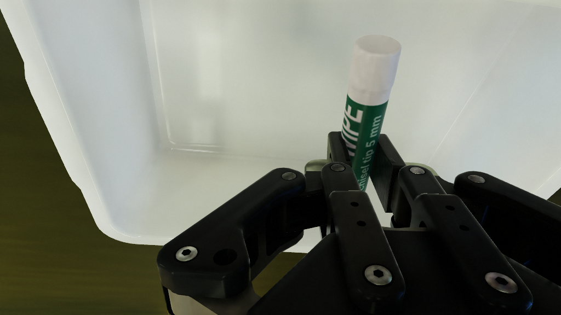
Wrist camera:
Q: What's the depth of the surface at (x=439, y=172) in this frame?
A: Roughly 15.0 inches from the viewpoint.
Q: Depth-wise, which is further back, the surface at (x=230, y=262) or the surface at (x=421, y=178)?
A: The surface at (x=421, y=178), I'd say.
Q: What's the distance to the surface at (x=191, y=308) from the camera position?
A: The depth is 3.4 inches.
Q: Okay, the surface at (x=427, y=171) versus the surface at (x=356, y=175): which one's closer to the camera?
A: It looks like the surface at (x=427, y=171) is nearer.
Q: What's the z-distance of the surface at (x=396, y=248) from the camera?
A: Around 3.6 inches.
